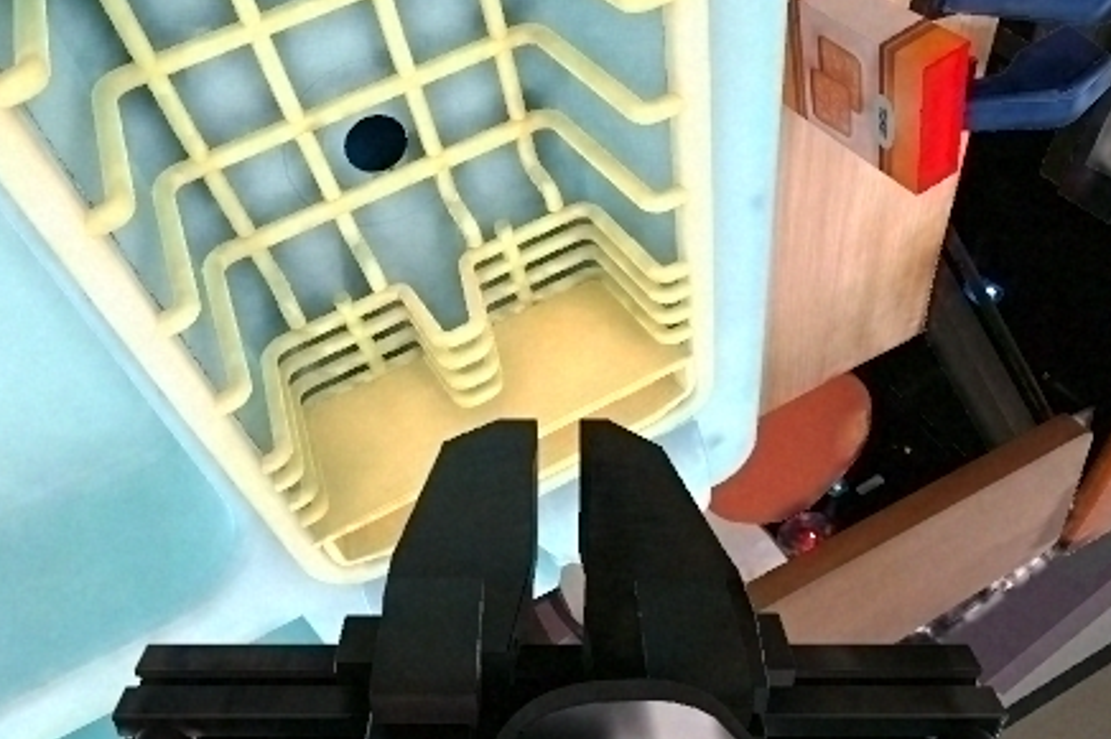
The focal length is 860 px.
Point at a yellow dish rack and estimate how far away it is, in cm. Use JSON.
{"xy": [600, 337], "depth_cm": 24.9}
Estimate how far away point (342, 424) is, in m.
0.242
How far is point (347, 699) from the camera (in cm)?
9.7
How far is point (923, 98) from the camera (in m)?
0.240
